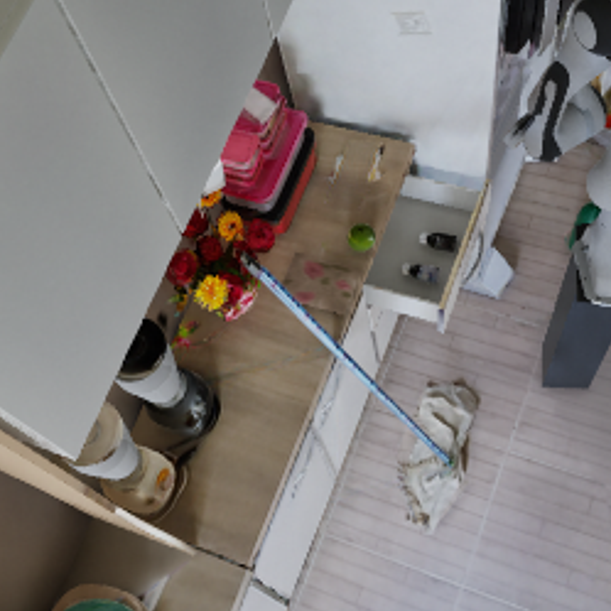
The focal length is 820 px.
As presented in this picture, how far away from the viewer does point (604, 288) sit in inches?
74.97

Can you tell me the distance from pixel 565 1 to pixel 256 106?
0.69 m

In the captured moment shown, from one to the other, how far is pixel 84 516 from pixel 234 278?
64.1 centimetres

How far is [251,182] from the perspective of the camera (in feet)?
6.48

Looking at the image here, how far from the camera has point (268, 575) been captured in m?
1.99

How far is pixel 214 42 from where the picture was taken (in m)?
1.20

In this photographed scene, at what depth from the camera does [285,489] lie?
1.91 m

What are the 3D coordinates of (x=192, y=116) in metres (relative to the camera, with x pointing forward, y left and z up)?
(1.195, 0.162, 0.267)

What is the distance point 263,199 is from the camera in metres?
1.99

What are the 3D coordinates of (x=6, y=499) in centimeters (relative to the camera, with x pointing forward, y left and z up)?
(149.5, 56.4, -36.5)

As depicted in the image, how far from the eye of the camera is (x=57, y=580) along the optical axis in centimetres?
176.6

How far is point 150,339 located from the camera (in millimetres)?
1638
